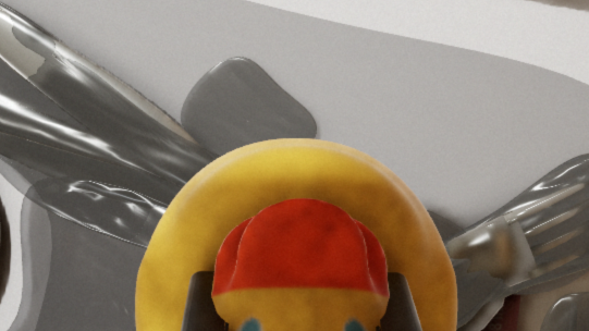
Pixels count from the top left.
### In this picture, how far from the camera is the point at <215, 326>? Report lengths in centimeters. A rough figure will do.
Somewhere near 14 cm.

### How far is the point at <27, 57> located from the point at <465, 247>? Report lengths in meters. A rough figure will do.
That's roughly 0.17 m.

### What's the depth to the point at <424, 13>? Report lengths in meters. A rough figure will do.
I'd estimate 0.33 m.

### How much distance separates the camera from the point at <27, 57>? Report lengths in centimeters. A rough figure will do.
That's 32 cm.

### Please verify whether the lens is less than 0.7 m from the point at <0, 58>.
yes

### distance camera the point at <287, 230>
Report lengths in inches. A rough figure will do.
Maybe 5 in.

